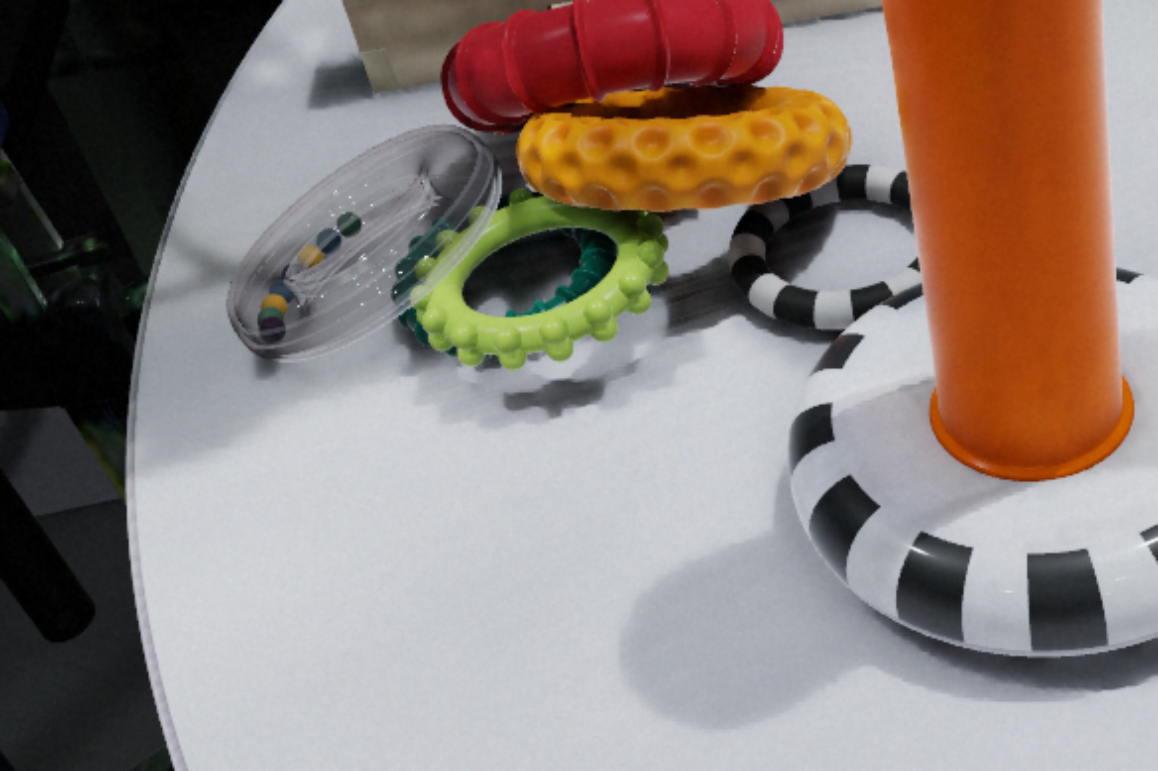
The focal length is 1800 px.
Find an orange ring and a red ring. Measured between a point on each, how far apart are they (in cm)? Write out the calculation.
Orange ring: pixel (637, 151), depth ≈ 43.9 cm
Red ring: pixel (550, 42), depth ≈ 46.2 cm
Difference in the image plane ≈ 3.6 cm
Depth difference = 46.2 - 43.9 = 2.3 cm
Straight-line distance = √(difference in the image plane² + depth difference²) = √(3.6² + 2.3²) = 4.3 cm
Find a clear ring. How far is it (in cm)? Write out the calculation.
Location: (369, 278)
Edge pixels: (242, 342), (487, 146)
Size in the image = √((487 - 242)² + (342 - 146)²) = 314 px
Actual size ≈ 8.1 cm
Distance from the camera = focal length · actual size / size in the image = 1800 · 8.1 / 314 = 46.4 cm
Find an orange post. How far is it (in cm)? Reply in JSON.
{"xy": [1073, 454], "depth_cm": 36.5}
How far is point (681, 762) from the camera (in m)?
0.362
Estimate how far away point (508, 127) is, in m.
0.503
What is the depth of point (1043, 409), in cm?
35.6
